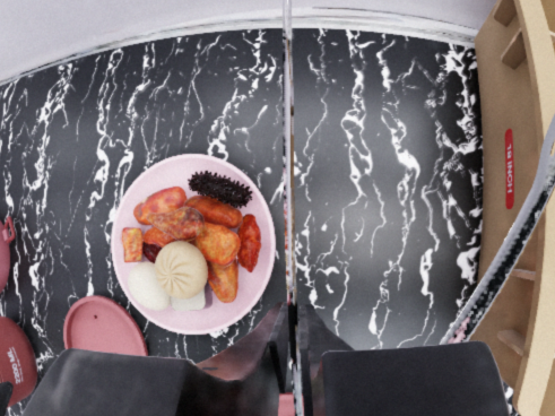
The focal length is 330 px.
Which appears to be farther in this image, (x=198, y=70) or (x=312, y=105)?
(x=198, y=70)

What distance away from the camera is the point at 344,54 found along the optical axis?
1.225 ft

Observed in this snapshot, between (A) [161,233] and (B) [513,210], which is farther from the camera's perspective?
(A) [161,233]

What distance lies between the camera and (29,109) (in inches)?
17.18

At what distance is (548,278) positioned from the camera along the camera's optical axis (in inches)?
6.44

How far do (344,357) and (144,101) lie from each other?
0.444 meters

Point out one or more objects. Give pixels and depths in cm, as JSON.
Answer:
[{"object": "beige round bun", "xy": [184, 282], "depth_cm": 30.2}]

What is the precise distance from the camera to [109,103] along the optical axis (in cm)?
41.0

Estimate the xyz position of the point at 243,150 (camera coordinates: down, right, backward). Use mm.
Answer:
(-66, -40, -377)

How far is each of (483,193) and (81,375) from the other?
40.5cm

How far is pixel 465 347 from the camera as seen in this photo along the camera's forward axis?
3.1 centimetres

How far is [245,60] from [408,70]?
20.2cm

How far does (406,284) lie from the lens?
339mm

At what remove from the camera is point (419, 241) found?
34.2 cm

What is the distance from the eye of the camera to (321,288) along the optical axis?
0.351 metres

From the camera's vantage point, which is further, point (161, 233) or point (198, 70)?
point (198, 70)

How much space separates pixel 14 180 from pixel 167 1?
0.368m

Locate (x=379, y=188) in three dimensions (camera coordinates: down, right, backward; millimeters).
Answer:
(-23, 113, -353)
